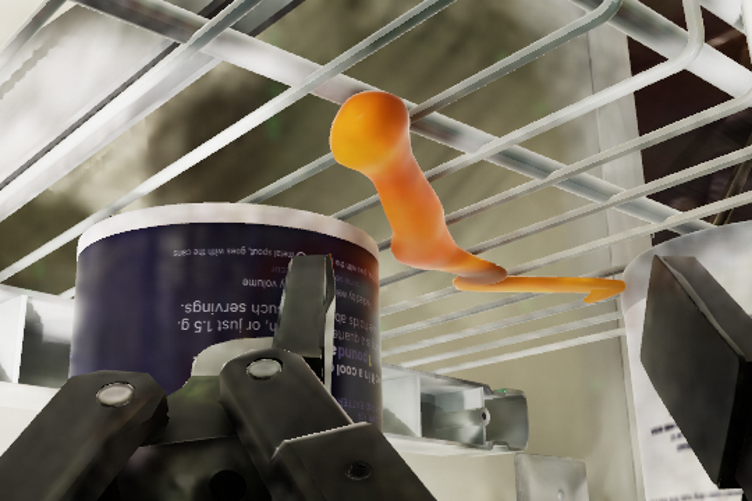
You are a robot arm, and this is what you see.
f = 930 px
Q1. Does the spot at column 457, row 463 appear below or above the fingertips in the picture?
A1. The spot at column 457, row 463 appears below the fingertips in the picture.

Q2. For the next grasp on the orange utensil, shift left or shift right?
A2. To line up with the orange utensil, the gripper must shift left.

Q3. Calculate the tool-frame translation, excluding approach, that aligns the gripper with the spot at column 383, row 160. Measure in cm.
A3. To line the gripper up with the spot at column 383, row 160 in its own frame, it should move 1.8 centimetres to the left and 1.6 centimetres up.

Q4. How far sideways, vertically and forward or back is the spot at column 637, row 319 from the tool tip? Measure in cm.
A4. Using the gripper's own axes, the move from the fingertips to the spot at column 637, row 319 is 6.2 centimetres to the right, 5.5 centimetres down and 9.7 centimetres forward.

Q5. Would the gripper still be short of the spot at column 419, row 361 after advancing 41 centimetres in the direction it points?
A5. nope

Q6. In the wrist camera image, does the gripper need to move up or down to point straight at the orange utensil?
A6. Aiming the end effector at the orange utensil requires, in the camera image, a move up.

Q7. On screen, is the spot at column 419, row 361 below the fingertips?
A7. Yep.

